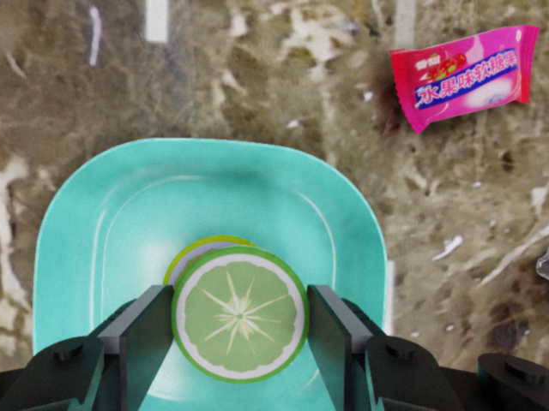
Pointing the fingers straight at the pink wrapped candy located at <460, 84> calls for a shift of 0.088 metres to the right and 0.087 metres up.
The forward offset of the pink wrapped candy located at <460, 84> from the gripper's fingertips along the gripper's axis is 0.015 metres.
